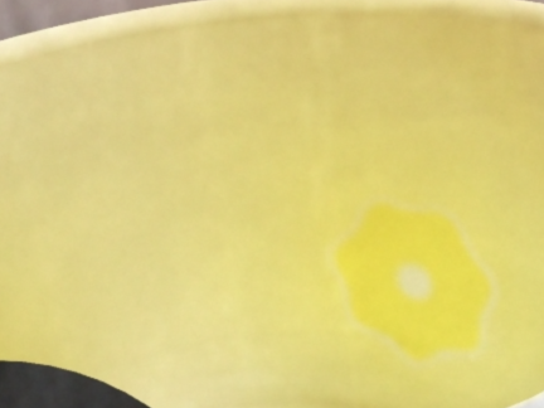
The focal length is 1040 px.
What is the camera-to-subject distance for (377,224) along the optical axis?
10.8 centimetres

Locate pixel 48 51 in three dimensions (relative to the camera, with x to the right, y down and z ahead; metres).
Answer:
(-0.022, -0.015, 0.100)

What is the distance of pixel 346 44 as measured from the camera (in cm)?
10.1

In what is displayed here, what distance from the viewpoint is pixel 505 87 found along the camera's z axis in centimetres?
9.3

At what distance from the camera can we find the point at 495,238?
0.329 ft

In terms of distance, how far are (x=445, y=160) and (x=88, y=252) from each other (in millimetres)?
38

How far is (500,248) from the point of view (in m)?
0.100

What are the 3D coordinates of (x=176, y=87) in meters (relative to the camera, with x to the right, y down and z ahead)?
(-0.010, -0.012, 0.105)

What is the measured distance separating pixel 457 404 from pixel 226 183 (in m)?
0.033

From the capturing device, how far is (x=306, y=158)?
107 millimetres

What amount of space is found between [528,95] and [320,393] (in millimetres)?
43

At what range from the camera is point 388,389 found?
11.4 centimetres

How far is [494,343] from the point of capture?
0.105 meters

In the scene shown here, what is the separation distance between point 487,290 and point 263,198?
0.025 m

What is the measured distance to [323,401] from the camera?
11.7 cm

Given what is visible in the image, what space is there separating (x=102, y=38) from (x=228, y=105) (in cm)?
1.4

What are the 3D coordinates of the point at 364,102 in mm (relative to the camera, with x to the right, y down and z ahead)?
(9, -10, 103)
